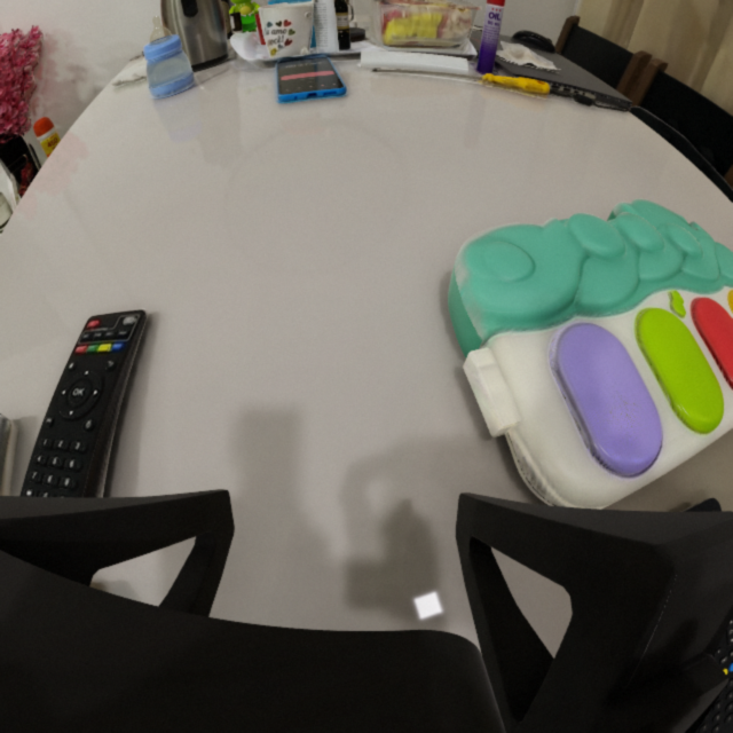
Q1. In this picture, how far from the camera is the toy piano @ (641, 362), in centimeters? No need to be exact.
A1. 16 centimeters

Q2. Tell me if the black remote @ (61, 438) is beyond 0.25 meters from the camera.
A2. No

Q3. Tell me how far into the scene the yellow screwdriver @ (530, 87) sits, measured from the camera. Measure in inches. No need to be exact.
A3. 15 inches

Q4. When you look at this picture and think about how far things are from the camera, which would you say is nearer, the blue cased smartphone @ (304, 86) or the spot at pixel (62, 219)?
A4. The spot at pixel (62, 219)

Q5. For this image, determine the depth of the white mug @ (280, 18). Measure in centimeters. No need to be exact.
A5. 37 centimeters

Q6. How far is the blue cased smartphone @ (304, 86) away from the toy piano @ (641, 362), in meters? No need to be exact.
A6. 0.44 meters

